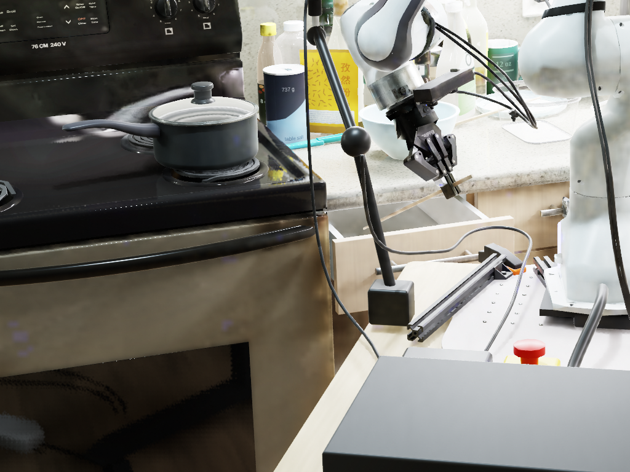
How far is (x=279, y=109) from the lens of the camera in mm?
3011

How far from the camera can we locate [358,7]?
8.534 feet

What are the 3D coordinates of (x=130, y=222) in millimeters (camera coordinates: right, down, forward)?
(-295, -21, 2534)

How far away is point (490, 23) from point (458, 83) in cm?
79.7

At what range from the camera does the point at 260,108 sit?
3.173m

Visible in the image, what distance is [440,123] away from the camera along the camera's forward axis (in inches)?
111.88

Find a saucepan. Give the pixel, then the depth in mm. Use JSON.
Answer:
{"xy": [178, 144], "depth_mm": 2656}

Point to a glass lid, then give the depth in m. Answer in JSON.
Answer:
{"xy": [179, 111], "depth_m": 2.677}

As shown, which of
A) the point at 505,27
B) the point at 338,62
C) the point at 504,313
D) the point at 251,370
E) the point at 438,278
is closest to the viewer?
the point at 504,313

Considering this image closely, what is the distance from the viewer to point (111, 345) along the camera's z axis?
101.60 inches

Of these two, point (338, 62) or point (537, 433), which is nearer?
point (537, 433)

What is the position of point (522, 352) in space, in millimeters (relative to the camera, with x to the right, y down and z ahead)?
(254, 143, 1937)

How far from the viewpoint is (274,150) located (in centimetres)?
282.2

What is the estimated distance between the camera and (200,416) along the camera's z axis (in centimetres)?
266.0

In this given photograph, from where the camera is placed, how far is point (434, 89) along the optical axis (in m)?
2.545

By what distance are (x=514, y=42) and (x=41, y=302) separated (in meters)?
1.285

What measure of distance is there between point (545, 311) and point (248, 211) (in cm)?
58.0

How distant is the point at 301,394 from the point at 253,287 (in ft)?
0.719

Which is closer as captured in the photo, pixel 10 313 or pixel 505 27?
pixel 10 313
